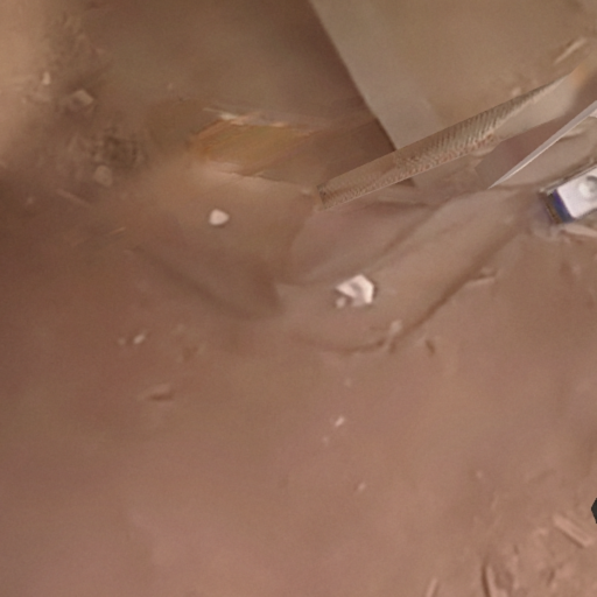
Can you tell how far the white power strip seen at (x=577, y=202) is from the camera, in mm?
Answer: 1012 millimetres or so.
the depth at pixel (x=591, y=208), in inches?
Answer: The depth is 39.8 inches.
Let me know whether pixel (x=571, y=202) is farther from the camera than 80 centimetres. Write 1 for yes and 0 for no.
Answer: 1
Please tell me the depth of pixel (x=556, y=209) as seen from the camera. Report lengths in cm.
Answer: I'd say 103.6 centimetres.
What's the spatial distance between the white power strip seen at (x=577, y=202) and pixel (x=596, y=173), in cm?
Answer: I'd say 5.7 centimetres.
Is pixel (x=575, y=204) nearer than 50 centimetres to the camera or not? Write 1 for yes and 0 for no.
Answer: 0
